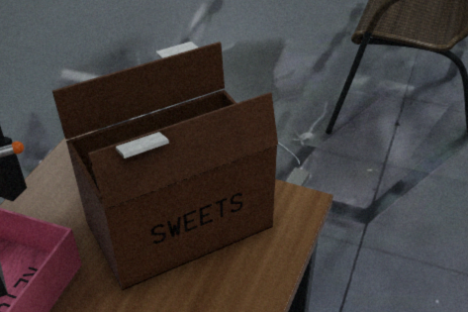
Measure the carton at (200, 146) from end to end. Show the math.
Actual size ~ 20.7 cm
Edges: (79, 193), (274, 119)
Apparent size = sqrt((274 - 79)**2 + (193 - 119)**2) = 209 px
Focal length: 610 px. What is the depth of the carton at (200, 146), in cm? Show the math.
Depth = focal length * actual size / apparent size = 610 * 20.7 / 209 = 60.4 cm
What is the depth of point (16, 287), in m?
0.608
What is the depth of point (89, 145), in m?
0.612
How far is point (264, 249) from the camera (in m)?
0.649
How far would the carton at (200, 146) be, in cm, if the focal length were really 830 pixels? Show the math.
Depth = focal length * actual size / apparent size = 830 * 20.7 / 209 = 82.2 cm
